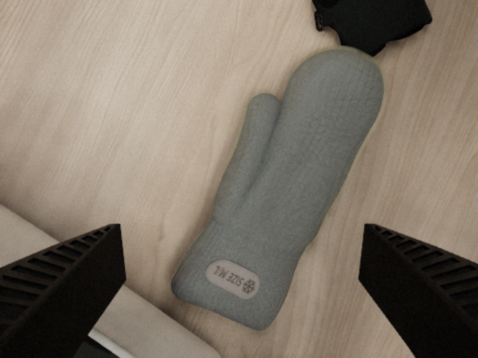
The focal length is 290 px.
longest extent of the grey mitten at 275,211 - 8.5 inches
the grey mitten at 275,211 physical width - 3.5 inches
